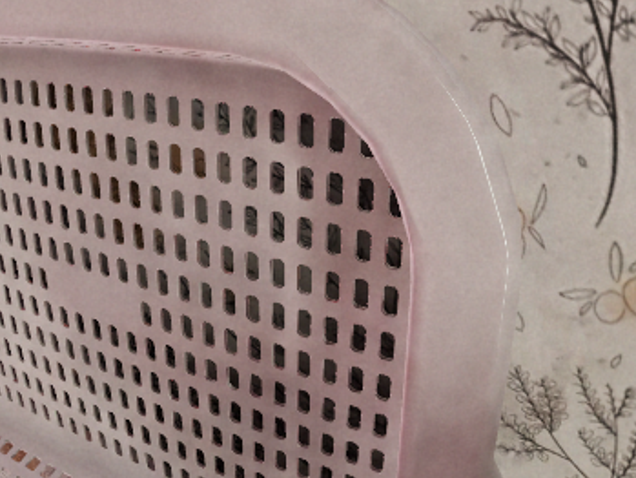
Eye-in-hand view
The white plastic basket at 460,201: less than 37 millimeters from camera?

No

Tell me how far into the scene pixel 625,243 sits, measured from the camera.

~175 millimeters

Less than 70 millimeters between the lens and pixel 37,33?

No

